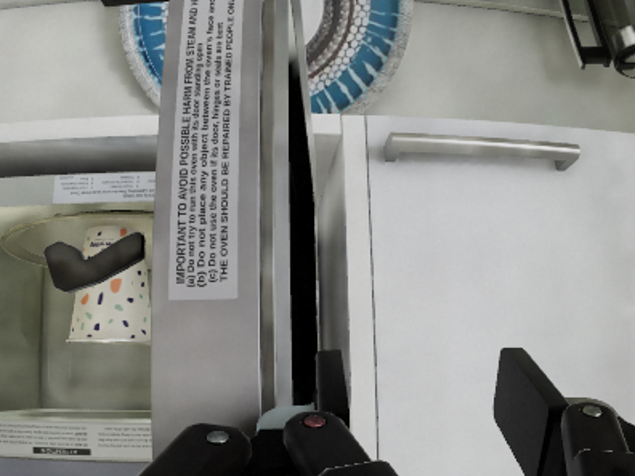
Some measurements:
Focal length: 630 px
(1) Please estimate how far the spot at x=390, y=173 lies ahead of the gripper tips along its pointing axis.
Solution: 37.5 cm more.
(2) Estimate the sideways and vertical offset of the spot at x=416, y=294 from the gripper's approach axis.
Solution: Shift 5.8 cm right and 8.2 cm down.
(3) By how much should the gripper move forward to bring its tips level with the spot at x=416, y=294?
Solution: 33.2 cm in the pointing direction.
